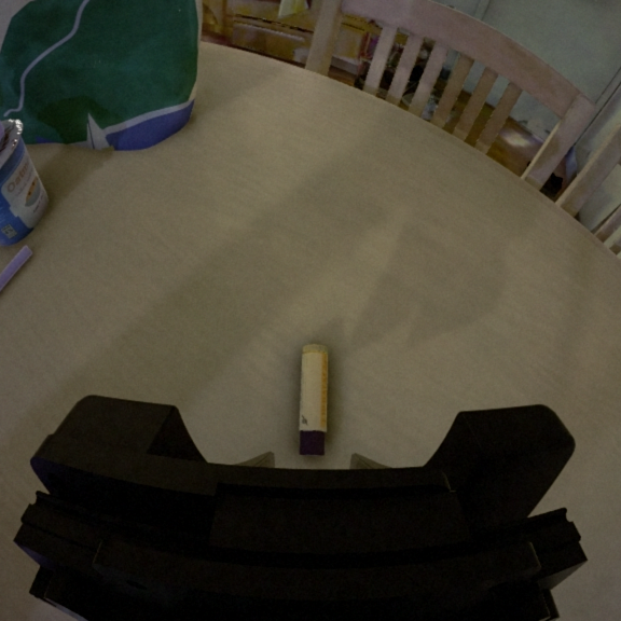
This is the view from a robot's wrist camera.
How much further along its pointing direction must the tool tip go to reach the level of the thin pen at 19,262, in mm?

103 mm.

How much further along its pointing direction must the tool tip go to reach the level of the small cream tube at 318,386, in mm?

54 mm.

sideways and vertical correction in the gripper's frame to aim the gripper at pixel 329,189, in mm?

Right: 13 mm; up: 101 mm.

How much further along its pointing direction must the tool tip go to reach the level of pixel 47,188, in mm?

176 mm.

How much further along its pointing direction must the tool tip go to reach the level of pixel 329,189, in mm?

197 mm.

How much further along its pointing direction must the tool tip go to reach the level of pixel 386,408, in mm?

60 mm.

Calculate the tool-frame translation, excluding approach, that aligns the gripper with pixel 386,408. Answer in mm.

Right: 47 mm; down: 21 mm.

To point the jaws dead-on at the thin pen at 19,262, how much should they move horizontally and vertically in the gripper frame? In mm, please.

Left: 251 mm; up: 75 mm.

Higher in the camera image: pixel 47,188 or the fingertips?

Pixel 47,188.

